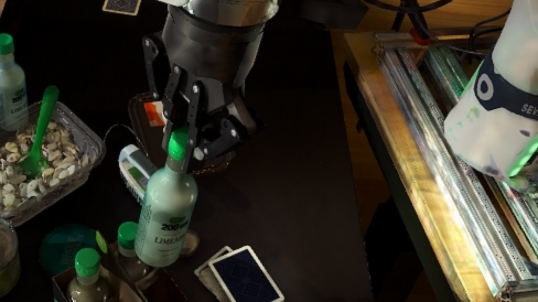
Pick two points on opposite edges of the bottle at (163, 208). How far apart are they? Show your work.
True span ≈ 4.7 cm
Opposite edges: (143, 202), (191, 216)
Apparent span = √((191 - 143)² + (216 - 202)²) = 50 px
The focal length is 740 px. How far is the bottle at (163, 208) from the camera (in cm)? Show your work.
Depth = focal length × true span / apparent span = 740 × 4.7 / 50 = 69.6 cm
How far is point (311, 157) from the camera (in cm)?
112.0
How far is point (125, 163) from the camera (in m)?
1.043
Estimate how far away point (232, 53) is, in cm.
53.3
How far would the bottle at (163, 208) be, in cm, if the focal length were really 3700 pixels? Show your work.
Depth = focal length × true span / apparent span = 3700 × 4.7 / 50 = 347.8 cm
